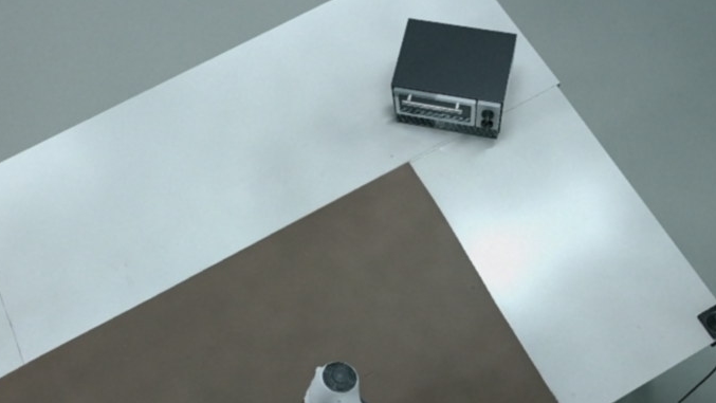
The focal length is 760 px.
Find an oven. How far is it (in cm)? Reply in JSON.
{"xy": [450, 88], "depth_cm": 194.7}
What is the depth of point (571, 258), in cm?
193.6
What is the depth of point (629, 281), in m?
1.900
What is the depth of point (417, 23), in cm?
203.4
